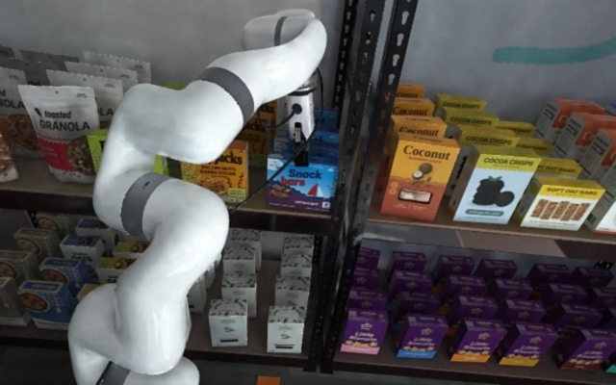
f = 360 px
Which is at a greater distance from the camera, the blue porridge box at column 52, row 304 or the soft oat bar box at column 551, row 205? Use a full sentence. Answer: In this photo, of the blue porridge box at column 52, row 304 and the soft oat bar box at column 551, row 205, the more distant one is the blue porridge box.
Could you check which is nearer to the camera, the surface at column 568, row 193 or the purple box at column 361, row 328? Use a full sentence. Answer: Between the surface at column 568, row 193 and the purple box at column 361, row 328, the one more in the foreground is the surface at column 568, row 193.
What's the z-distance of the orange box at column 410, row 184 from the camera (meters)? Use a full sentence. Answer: The orange box at column 410, row 184 is at a depth of 0.845 m.
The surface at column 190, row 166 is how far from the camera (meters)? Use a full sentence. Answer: From where the picture was taken, the surface at column 190, row 166 is about 0.832 m away.
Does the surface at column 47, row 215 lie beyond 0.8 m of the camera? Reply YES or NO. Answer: YES.
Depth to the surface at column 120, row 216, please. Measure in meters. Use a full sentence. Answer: The depth of the surface at column 120, row 216 is 0.443 m.
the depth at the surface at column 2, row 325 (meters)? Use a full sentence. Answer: The distance from the camera to the surface at column 2, row 325 is 1.255 m.
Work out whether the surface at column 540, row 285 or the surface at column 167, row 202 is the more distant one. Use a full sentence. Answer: In terms of distance to the camera, between the surface at column 540, row 285 and the surface at column 167, row 202 the larger belongs to the surface at column 540, row 285.
